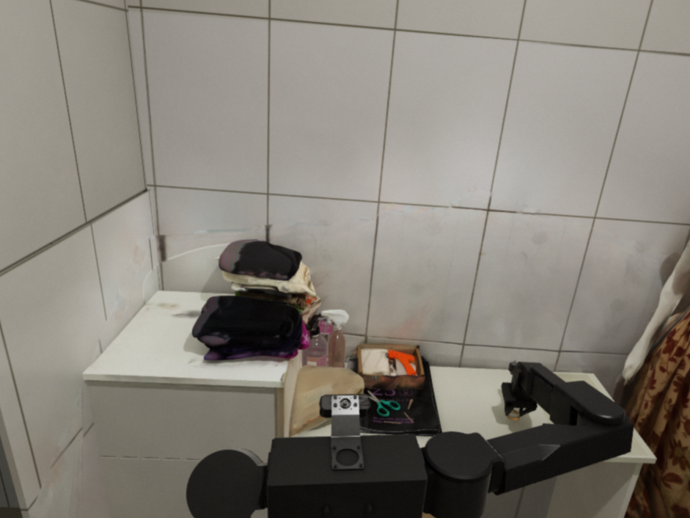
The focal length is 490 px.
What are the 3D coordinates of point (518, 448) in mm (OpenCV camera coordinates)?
(321, 353, 883)

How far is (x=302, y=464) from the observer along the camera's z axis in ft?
2.677

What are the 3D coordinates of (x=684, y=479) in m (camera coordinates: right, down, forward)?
(0.958, 0.623, 1.311)

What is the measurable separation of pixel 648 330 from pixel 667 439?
320 millimetres

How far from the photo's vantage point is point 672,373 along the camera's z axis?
1334 millimetres

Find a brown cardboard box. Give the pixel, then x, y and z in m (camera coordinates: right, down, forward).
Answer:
(368, 378), at (0.075, 0.373, 1.508)

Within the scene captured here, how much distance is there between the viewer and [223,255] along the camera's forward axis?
4.633 feet

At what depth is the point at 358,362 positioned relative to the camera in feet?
5.089

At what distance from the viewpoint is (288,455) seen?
2.735 feet

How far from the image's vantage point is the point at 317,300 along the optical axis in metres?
1.555

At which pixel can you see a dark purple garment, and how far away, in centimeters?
[276,352], 123.7 centimeters

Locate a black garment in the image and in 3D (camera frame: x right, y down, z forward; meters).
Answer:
(239, 309), at (-0.282, 0.139, 1.335)

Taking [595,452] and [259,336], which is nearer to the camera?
[595,452]

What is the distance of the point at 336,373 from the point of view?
56.05 inches

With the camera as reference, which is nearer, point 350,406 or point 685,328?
point 350,406

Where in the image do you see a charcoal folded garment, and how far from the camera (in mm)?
(258, 265), 1386 mm

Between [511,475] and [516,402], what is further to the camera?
[516,402]

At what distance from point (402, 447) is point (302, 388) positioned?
607 mm

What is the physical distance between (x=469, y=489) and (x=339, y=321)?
75.9 cm

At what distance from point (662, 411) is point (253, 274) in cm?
124.0

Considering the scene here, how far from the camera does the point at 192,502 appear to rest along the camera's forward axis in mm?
794
